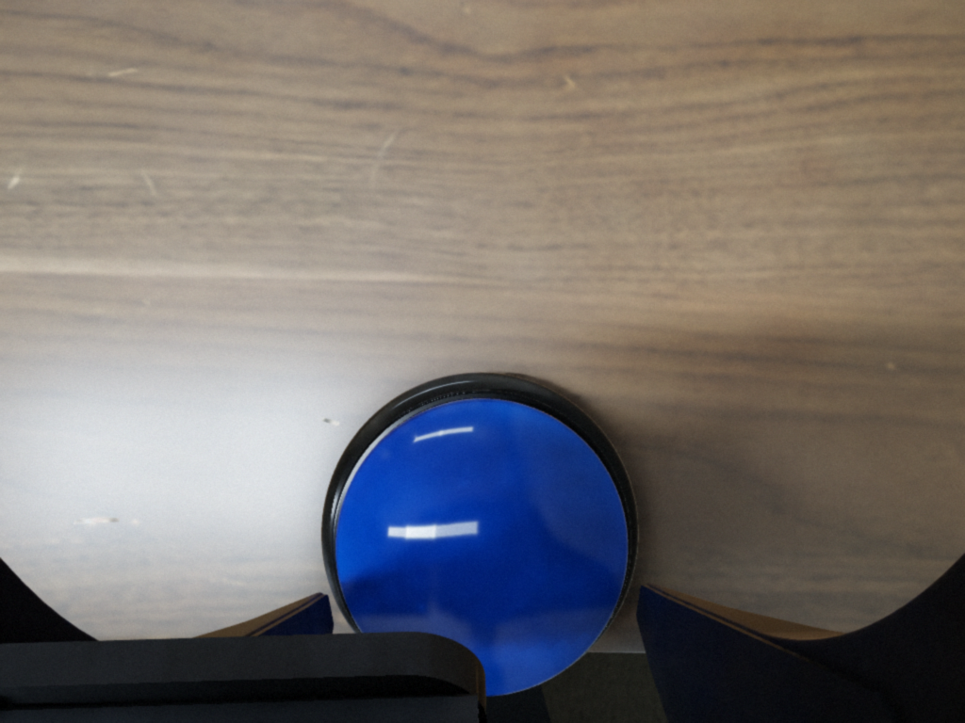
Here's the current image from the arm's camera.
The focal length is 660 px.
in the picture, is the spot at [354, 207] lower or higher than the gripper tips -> Higher.
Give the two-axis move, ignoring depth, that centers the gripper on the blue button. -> 0.2 cm left and 2.3 cm up.
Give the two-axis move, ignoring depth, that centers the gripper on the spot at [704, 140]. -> 7.1 cm right and 8.6 cm up.
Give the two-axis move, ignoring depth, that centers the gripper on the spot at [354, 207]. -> 3.7 cm left and 6.9 cm up.
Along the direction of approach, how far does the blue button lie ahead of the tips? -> 0.9 cm.
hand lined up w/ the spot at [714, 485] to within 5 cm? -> No.
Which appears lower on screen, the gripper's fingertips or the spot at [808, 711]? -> The spot at [808, 711].
